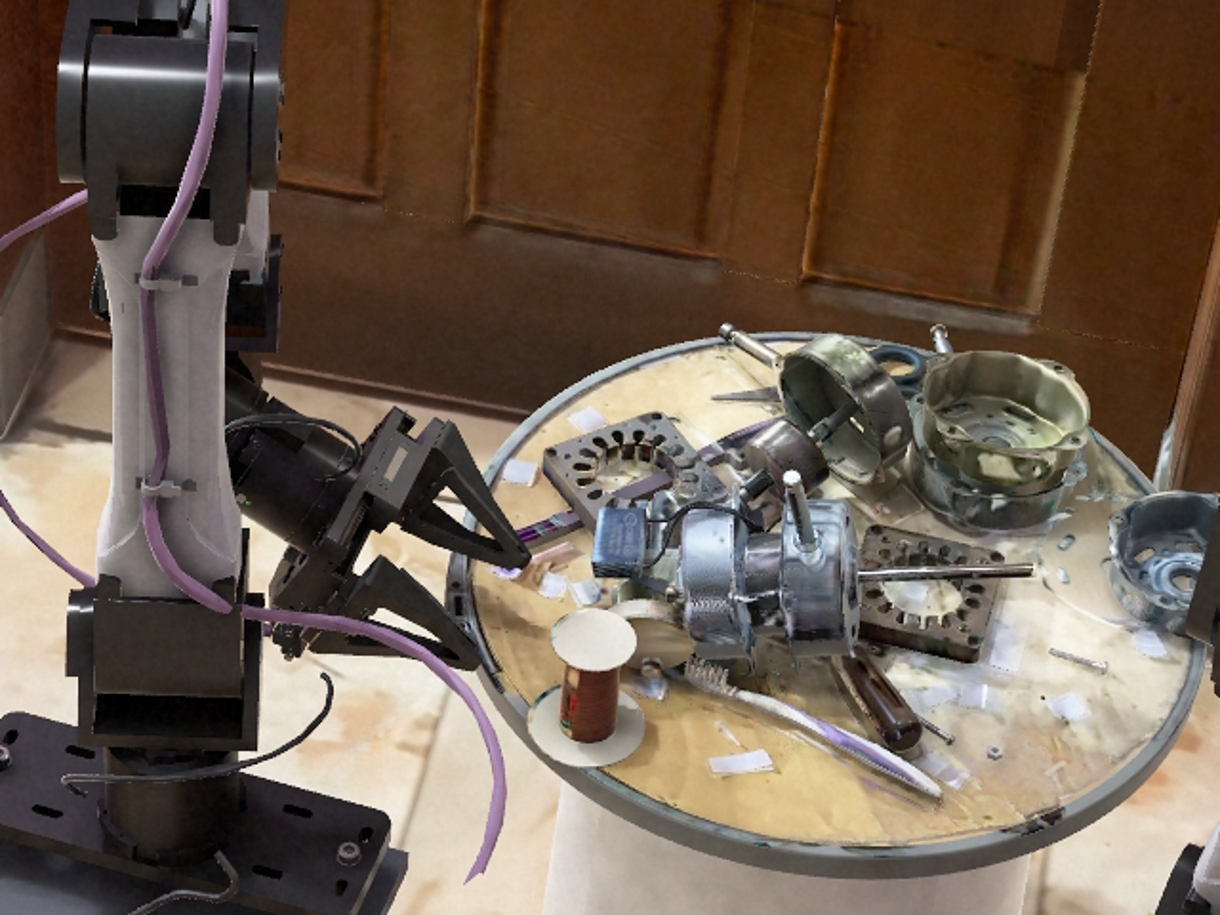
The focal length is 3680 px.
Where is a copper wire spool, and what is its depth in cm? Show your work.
Position in the image: (609, 732)
Opposite edges: (587, 608), (587, 768)
Size in the image = 768 - 608 = 160 px
Actual size ≈ 8.0 cm
Distance = focal length * actual size / size in the image = 3680 * 8.0 / 160 = 184.0 cm
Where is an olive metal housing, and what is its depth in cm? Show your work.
Position in the image: (992, 391)
Opposite edges: (922, 418), (1089, 418)
Size in the image = 1089 - 922 = 167 px
Actual size ≈ 8.9 cm
Distance = focal length * actual size / size in the image = 3680 * 8.9 / 167 = 196.1 cm
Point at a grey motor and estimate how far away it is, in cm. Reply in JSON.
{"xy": [696, 588], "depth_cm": 182.6}
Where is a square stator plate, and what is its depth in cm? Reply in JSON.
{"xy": [576, 475], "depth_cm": 194.4}
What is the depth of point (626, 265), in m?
2.58
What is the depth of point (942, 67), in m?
2.42
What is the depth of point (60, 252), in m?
2.68
